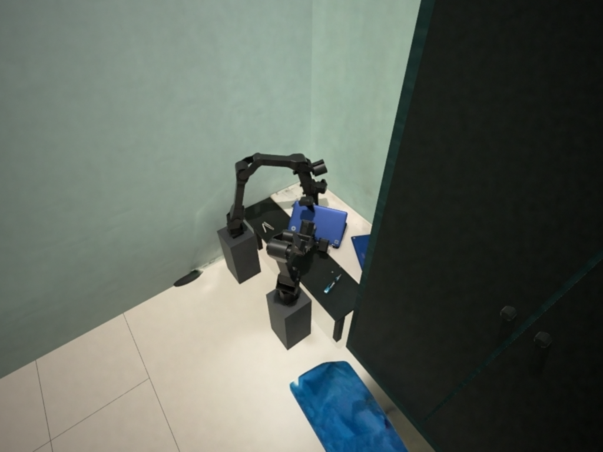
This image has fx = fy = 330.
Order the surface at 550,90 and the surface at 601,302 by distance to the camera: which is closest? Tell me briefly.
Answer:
Going with the surface at 550,90.
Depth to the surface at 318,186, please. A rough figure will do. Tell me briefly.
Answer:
I'd estimate 147 cm.
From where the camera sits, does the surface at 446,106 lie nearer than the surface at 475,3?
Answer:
no
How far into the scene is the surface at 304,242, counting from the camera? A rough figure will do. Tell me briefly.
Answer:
It's about 129 cm away.
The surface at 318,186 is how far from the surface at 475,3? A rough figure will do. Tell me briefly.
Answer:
Best guess: 101 cm.
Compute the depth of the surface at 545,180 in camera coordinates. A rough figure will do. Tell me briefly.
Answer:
Depth: 51 cm.
